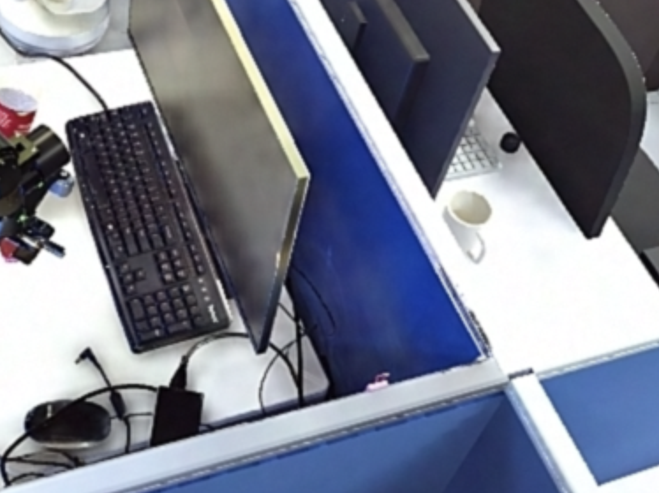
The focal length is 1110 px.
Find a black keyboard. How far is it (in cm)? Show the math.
Location: (136, 264)
Opposite edges: (93, 242), (193, 209)
Size in pixels = sqrt((193 - 93)**2 + (242 - 209)**2) = 105 px
True size ~ 15.8 cm
Depth = focal length * true size / size in pixels = 1110 * 15.8 / 105 = 167.0 cm
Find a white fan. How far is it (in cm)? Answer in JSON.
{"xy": [50, 7], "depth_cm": 197.3}
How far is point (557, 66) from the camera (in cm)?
187.1
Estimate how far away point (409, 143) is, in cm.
168.6
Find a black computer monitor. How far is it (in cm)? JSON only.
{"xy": [245, 205], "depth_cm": 136.3}
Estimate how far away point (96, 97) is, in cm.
185.6
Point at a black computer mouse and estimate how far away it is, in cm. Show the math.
Location: (67, 435)
Opposite edges: (53, 447), (107, 411)
Size in pixels = sqrt((107 - 53)**2 + (447 - 411)**2) = 65 px
True size ~ 8.2 cm
Depth = focal length * true size / size in pixels = 1110 * 8.2 / 65 = 140.0 cm
